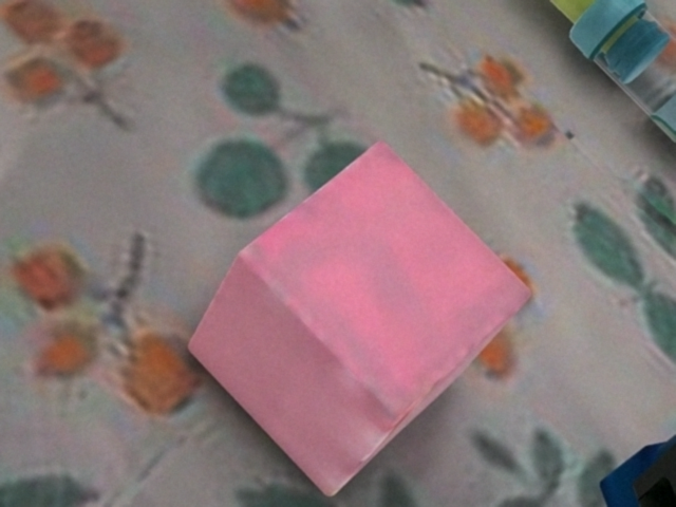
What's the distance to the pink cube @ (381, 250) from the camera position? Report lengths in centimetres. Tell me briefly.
52.0 cm, roughly.
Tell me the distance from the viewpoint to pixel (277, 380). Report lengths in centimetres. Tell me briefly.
About 52.9 cm from the camera.
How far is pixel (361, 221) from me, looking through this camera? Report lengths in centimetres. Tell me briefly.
Somewhere near 52.3 cm.
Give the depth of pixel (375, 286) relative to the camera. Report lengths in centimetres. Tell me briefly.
Roughly 51.3 cm.
